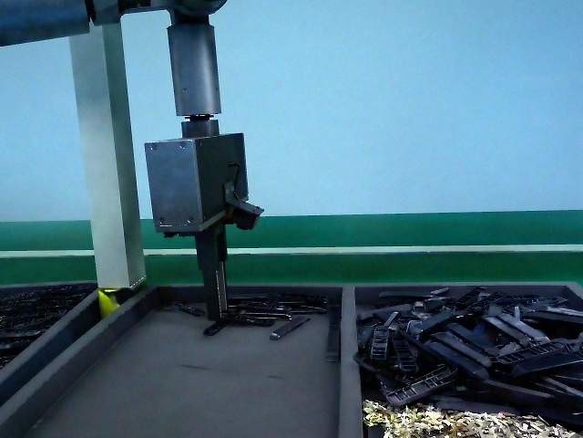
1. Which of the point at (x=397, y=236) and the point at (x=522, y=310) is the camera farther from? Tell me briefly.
The point at (x=397, y=236), by depth.
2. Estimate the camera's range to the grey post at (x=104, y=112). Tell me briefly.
509 millimetres, roughly.
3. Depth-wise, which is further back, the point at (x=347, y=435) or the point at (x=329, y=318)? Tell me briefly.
The point at (x=329, y=318), it's more distant.
